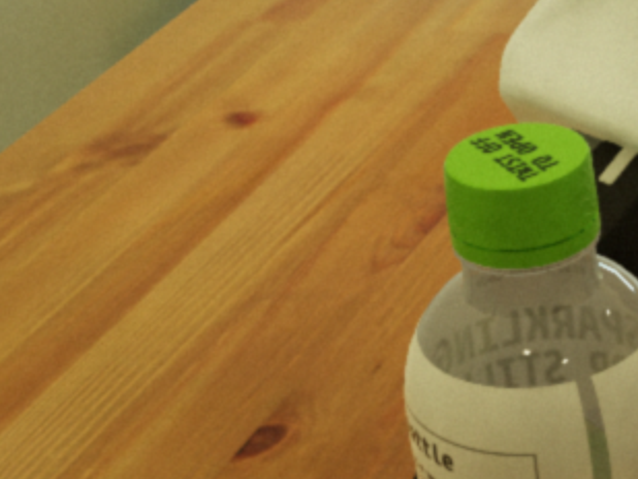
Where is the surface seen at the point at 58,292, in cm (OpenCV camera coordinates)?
(-11.9, 2.4, 91.0)

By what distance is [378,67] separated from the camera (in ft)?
3.542

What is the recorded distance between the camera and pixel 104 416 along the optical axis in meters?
0.808

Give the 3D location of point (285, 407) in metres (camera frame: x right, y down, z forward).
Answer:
(-0.013, 0.068, 0.790)

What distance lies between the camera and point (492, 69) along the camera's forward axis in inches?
41.43

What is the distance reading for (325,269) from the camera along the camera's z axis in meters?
0.887

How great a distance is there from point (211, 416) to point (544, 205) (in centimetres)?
42.5

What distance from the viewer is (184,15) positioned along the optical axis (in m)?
1.196

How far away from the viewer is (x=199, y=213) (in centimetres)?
95.8

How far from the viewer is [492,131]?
0.407 metres

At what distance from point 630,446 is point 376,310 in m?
0.450

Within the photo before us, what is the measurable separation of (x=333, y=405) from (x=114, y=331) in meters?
0.129

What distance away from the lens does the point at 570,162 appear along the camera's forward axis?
0.389 metres

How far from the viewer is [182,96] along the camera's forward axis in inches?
42.85

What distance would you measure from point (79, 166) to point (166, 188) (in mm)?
64

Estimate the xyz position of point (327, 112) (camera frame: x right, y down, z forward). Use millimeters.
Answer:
(4, -66, 1038)
